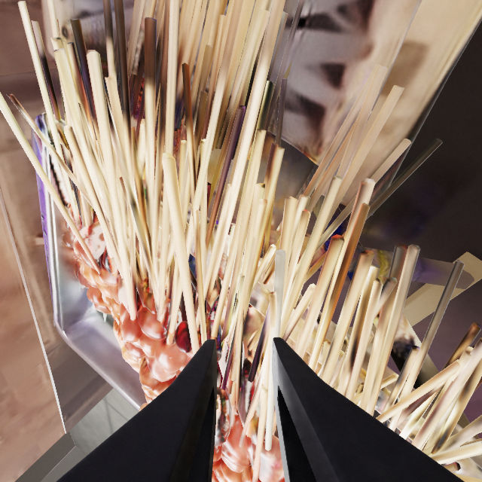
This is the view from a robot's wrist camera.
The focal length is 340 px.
Robot, is the bare wooden skewer near <217, 10> under 200 millimeters from your finger tips? (Y/N)
Answer:
Y
Robot, is the point at <265, 410> under 26 millimeters from your finger tips? (Y/N)
Answer:
N
Robot, is the point at <332, 239> under 80 millimeters from your finger tips? (Y/N)
Answer:
Y
Robot, is the point at <231, 104> under 290 millimeters from your finger tips? (Y/N)
Answer:
Y
